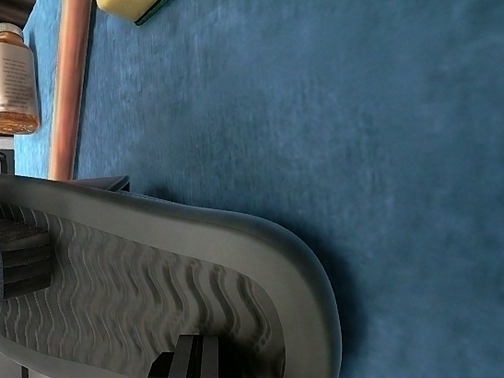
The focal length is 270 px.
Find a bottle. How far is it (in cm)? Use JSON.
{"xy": [10, 109], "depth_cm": 40.9}
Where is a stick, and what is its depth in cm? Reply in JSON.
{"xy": [77, 29], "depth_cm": 26.2}
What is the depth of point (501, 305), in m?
0.07
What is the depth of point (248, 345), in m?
0.09
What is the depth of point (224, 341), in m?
0.10
